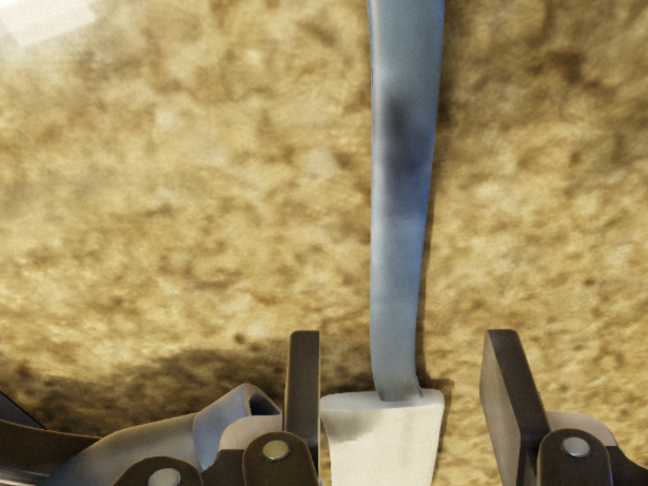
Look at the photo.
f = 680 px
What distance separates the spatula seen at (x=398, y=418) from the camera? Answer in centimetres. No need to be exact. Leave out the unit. 26
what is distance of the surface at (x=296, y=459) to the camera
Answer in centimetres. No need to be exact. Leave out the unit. 12
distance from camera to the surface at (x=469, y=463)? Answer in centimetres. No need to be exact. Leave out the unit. 30
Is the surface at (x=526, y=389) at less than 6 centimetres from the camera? no
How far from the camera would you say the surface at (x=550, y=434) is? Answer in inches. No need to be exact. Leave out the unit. 5
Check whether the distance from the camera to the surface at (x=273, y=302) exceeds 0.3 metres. no
